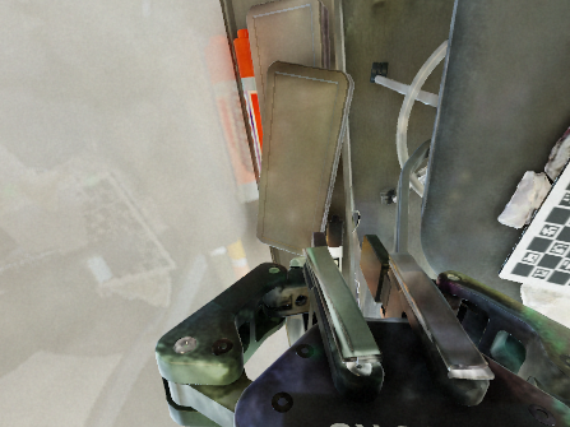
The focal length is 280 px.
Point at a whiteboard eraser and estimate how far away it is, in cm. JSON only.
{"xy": [304, 97], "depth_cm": 17.0}
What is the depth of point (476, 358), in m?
0.07
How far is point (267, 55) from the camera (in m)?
0.19
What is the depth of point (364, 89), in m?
0.98
